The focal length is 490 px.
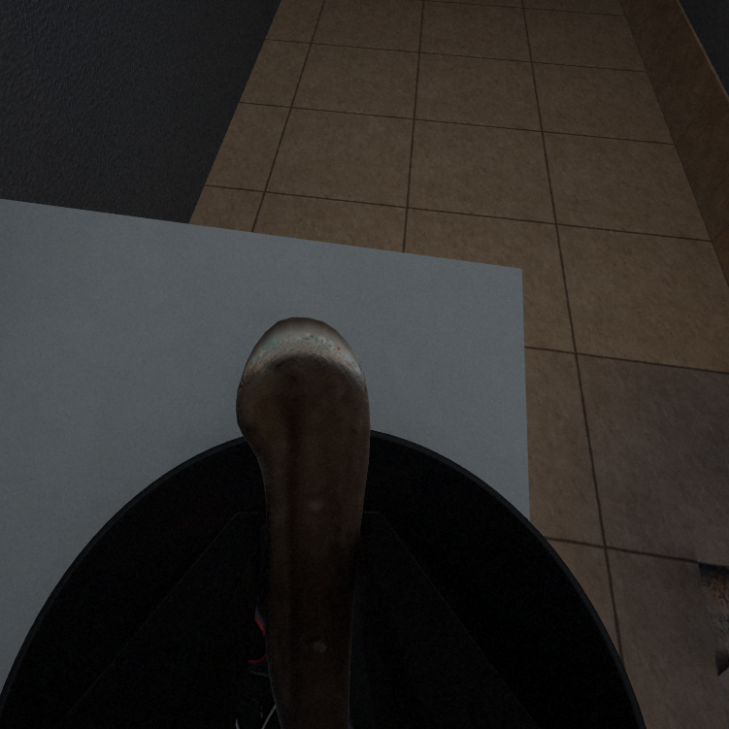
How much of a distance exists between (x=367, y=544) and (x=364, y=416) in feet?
0.072

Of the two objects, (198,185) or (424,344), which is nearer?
(424,344)

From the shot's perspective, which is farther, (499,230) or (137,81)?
(499,230)

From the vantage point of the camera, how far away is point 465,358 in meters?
0.395

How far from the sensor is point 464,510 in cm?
23.0

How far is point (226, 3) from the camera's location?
1.358 meters

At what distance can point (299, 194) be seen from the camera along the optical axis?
1431 millimetres

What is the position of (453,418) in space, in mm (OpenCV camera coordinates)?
(65, 38, 372)

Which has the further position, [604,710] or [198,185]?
[198,185]

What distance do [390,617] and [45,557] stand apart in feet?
1.080

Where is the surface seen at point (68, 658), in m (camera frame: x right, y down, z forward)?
(-0.115, 0.113, 0.192)

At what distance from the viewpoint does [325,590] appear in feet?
0.299

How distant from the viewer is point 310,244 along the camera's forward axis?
435 millimetres

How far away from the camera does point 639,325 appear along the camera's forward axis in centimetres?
129.6

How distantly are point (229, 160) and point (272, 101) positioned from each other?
0.344 metres

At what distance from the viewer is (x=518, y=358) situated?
398 millimetres

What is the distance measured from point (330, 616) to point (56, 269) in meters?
0.428

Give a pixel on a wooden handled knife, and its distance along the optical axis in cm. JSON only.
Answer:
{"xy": [316, 381], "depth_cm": 7.4}
